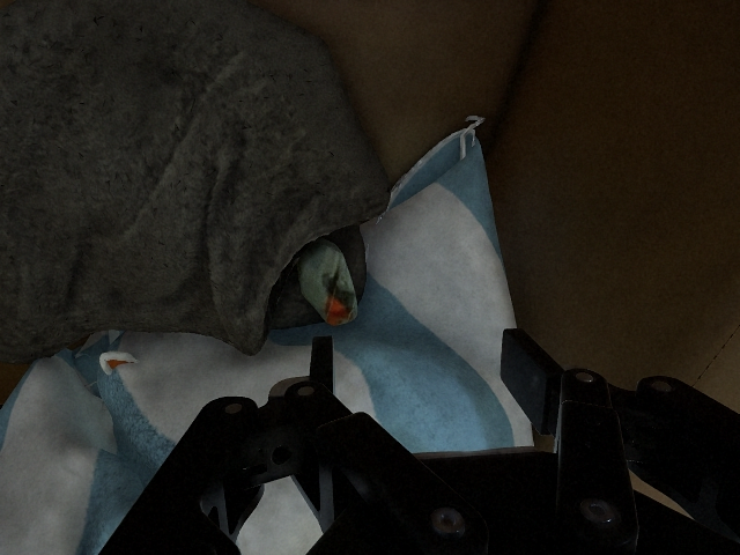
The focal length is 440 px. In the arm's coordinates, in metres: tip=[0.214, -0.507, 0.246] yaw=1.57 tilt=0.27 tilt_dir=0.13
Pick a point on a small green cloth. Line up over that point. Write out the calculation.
Small green cloth: pixel (319, 276)
Going straight down, the gripper lands at: (369, 196)
Gap right in the image ≈ -0.038 m
Gap up in the image ≈ -0.045 m
Image right, in the arm's axes = (cos(yaw), sin(yaw)) = (cos(1.57), sin(1.57)) = (0.001, 1.000)
Image up, in the arm's axes = (-sin(yaw), cos(yaw)) = (-1.000, 0.001)
Move = gap right × image right + gap up × image up = -0.038 × (0.001, 1.000) + (-0.045) × (-1.000, 0.001) = (0.045, -0.038) m
Goal = tip + move = (0.214, -0.507) + (0.045, -0.038) = (0.259, -0.545) m
Distance to move = √(0.045² + (-0.038)²) = 0.059 m
Lined up already (within 0.02 m)? 0.059 ≥ 0.02, so no
